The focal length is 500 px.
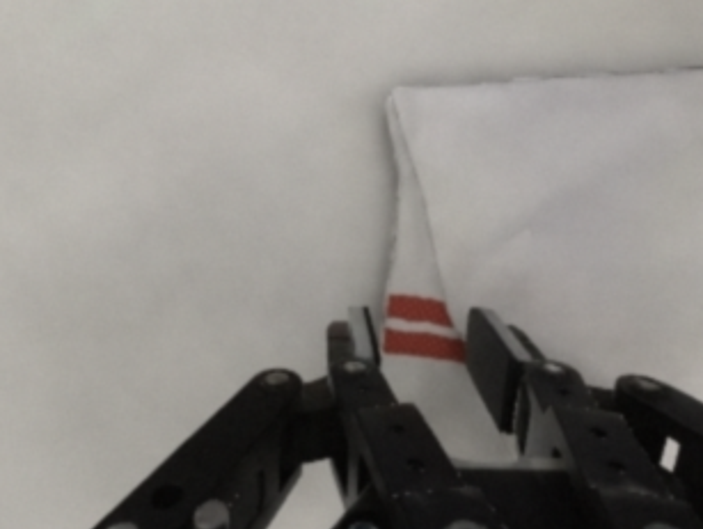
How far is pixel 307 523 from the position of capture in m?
0.231

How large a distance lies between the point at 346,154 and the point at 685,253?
0.425ft

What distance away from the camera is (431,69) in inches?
6.92

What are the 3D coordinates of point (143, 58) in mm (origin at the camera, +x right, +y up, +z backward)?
(-72, 70, -165)

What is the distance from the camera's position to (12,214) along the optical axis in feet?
0.577

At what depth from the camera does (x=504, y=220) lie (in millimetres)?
184

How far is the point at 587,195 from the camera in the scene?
0.606 feet

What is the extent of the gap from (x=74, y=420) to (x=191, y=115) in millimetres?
136

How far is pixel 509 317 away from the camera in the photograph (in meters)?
0.196

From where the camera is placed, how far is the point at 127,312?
19.2cm

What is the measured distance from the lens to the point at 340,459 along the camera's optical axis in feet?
0.384

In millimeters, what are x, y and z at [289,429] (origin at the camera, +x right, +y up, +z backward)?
(-14, -36, -110)

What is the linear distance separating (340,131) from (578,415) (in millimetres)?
120

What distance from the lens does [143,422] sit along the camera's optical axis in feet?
0.679

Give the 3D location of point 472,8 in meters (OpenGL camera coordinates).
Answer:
(0.039, 0.086, -0.171)
